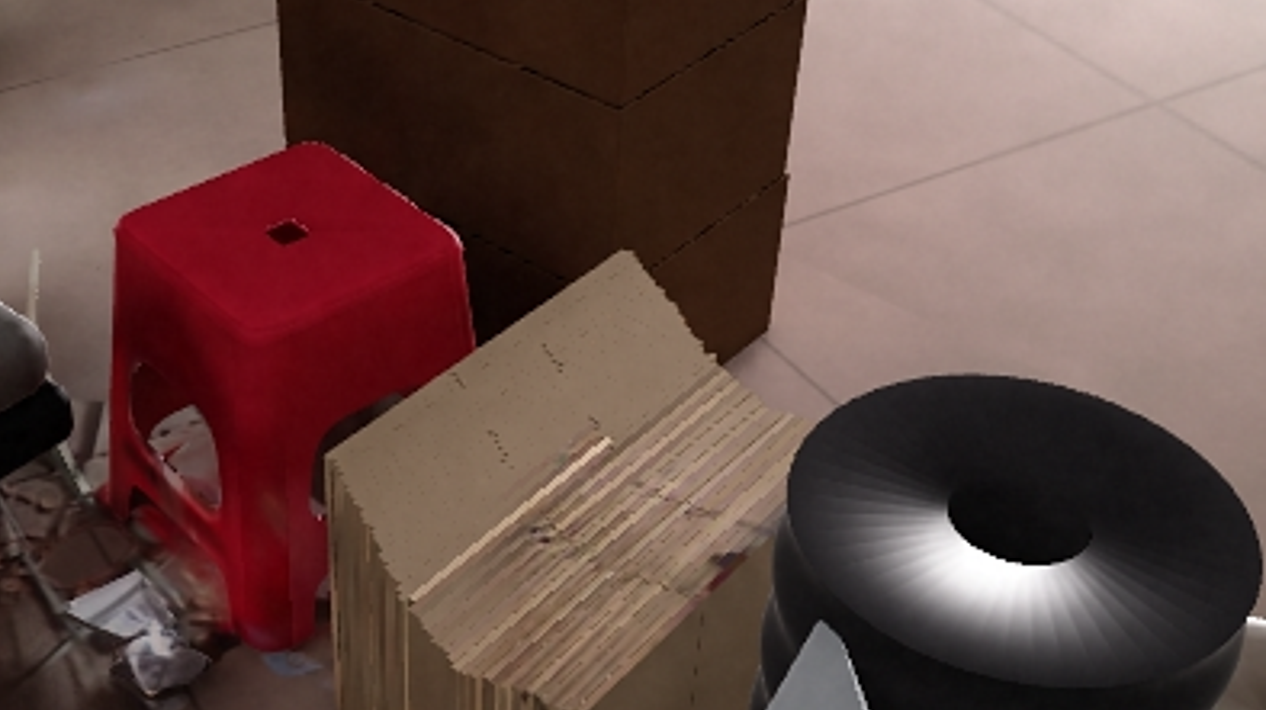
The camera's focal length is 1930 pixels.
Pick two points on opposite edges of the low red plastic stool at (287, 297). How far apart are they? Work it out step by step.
Real span: about 38.8 cm
Opposite edges: (165, 513), (362, 167)
Apparent span = sqrt((362 - 165)^2 + (513 - 167)^2) = 398 px
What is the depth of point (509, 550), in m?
1.487
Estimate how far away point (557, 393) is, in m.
1.640
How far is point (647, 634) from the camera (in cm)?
141.3
